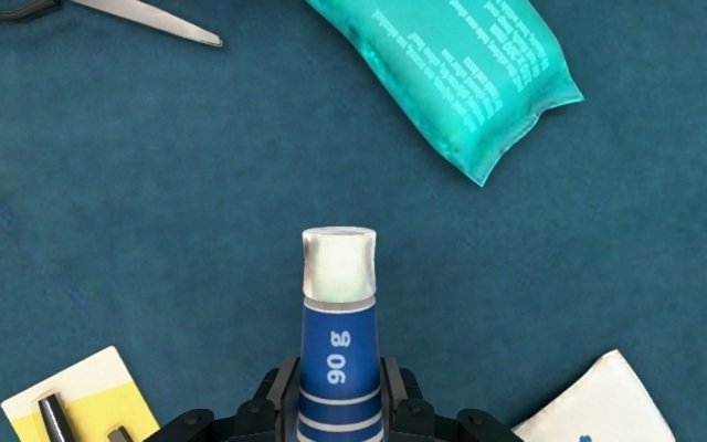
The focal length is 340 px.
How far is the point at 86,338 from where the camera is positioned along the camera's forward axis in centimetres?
24.8

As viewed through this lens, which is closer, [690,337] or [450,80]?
[450,80]

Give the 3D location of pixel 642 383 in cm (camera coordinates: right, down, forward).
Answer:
(20.9, 11.8, 24.8)

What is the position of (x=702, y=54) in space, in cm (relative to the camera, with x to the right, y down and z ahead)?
(24.4, -11.6, 24.0)

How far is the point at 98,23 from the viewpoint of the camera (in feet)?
0.789

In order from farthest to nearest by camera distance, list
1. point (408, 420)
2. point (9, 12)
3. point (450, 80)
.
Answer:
point (9, 12), point (450, 80), point (408, 420)

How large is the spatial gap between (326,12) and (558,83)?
0.154 metres

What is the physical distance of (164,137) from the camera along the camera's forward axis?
243 millimetres

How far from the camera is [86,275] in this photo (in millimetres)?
247

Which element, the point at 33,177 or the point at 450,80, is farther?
the point at 33,177

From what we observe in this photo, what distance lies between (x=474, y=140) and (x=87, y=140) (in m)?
0.265

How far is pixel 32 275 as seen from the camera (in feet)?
0.809

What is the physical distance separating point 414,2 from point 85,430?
1.194 ft

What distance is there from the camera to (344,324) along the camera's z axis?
132mm

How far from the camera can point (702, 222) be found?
244 mm

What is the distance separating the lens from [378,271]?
246 mm

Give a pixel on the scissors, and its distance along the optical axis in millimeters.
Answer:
(147, 12), 234 millimeters

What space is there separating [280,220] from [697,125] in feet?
0.991
